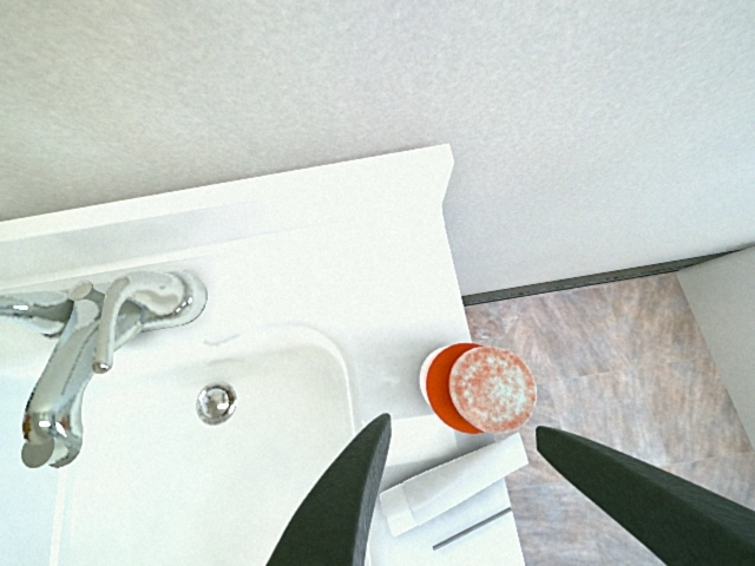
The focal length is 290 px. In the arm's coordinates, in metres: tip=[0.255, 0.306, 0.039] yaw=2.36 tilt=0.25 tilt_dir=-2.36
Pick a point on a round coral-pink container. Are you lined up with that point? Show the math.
Round coral-pink container: pixel (505, 386)
Going straight down, the gripper lands at: (449, 411)
Error right in the picture ≈ 0.031 m
Error up in the picture ≈ 0.017 m
Picture right, in the arm's axes = (cos(yaw), sin(yaw)) = (cos(2.36), sin(2.36)) = (-0.710, 0.704)
Picture up, in the arm's axes = (-sin(yaw), cos(yaw)) = (-0.704, -0.710)
Move = error right · picture right + error up · picture up = 0.031 · (-0.710, 0.704) + 0.017 · (-0.704, -0.710) = (-0.034, 0.010) m
Goal = tip + move = (0.255, 0.306) + (-0.034, 0.010) = (0.221, 0.316) m
Length of the move = √((-0.034)² + 0.010²) = 0.035 m
Lined up (within 0.02 m)? 0.035 ≥ 0.02, so no
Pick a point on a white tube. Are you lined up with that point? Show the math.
White tube: pixel (465, 474)
Going straight down, the gripper lands at: (449, 411)
Error right in the picture ≈ 0.013 m
Error up in the picture ≈ -0.049 m
Picture right, in the arm's axes = (cos(yaw), sin(yaw)) = (cos(2.36), sin(2.36)) = (-0.710, 0.704)
Picture up, in the arm's axes = (-sin(yaw), cos(yaw)) = (-0.704, -0.710)
Move = error right · picture right + error up · picture up = 0.013 · (-0.710, 0.704) + (-0.049) · (-0.704, -0.710) = (0.025, 0.044) m
Goal = tip + move = (0.255, 0.306) + (0.025, 0.044) = (0.280, 0.350) m
Length of the move = √(0.025² + 0.044²) = 0.051 m
Lined up (within 0.02 m)? 0.051 ≥ 0.02, so no
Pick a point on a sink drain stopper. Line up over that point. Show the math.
Sink drain stopper: pixel (218, 396)
Going straight down, the gripper lands at: (449, 411)
Error right in the picture ≈ -0.269 m
Error up in the picture ≈ -0.007 m, ignoring height (the point only appears above the landing spot because of the viewpoint)
Picture right, in the arm's axes = (cos(yaw), sin(yaw)) = (cos(2.36), sin(2.36)) = (-0.710, 0.704)
Picture up, in the arm's axes = (-sin(yaw), cos(yaw)) = (-0.704, -0.710)
Move = error right · picture right + error up · picture up = -0.269 · (-0.710, 0.704) + (-0.007) · (-0.704, -0.710) = (0.196, -0.184) m
Goal = tip + move = (0.255, 0.306) + (0.196, -0.184) = (0.451, 0.122) m
Length of the move = √(0.196² + (-0.184)²) = 0.269 m
Lined up before moving (within 0.02 m)? 0.269 ≥ 0.02, so no
